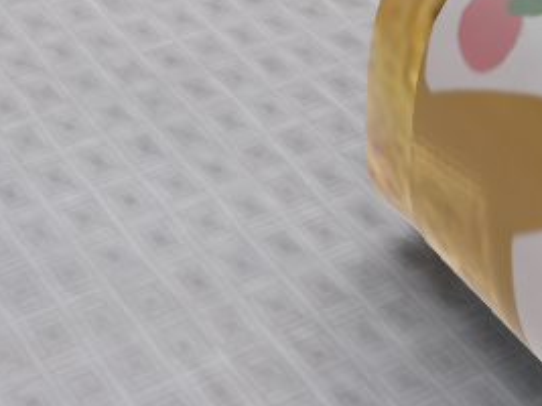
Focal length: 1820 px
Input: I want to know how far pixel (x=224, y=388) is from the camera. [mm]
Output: Roughly 257 mm.
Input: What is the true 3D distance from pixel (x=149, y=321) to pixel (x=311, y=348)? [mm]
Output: roughly 24 mm
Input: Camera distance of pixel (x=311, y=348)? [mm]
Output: Pixel (x=311, y=348) sits about 264 mm away.
